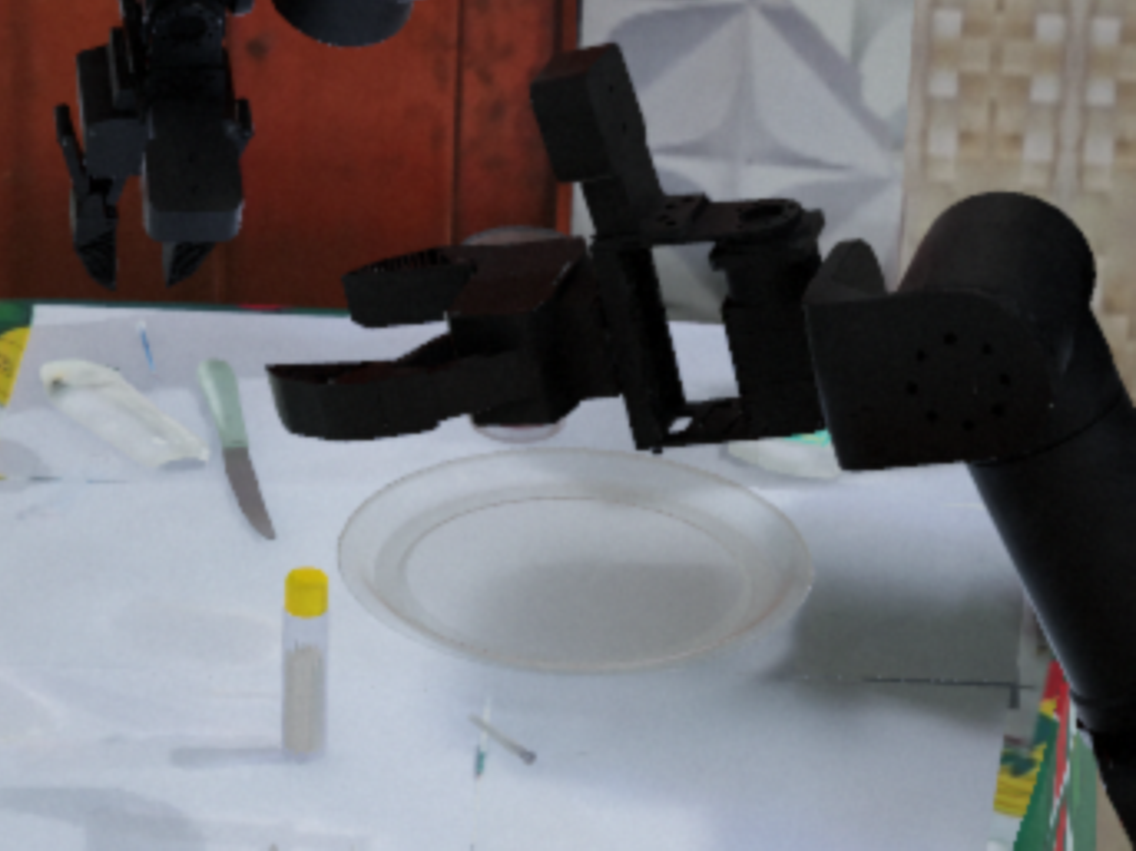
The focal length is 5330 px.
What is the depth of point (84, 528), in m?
2.732
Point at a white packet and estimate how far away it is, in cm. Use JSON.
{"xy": [144, 432], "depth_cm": 280.8}
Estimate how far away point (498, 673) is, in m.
2.598
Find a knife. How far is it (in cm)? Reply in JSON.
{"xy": [223, 389], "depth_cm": 285.7}
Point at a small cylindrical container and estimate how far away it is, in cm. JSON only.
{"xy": [312, 650], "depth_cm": 249.1}
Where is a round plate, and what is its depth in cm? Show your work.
Pixel: (597, 528)
Edge pixels: (338, 561), (810, 561)
Size in pixels = 810 − 338 = 472 px
Real size ≈ 23.7 cm
Distance = focal length × real size / size in pixels = 5330 × 23.7 / 472 = 267.6 cm
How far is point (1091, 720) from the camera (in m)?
2.267
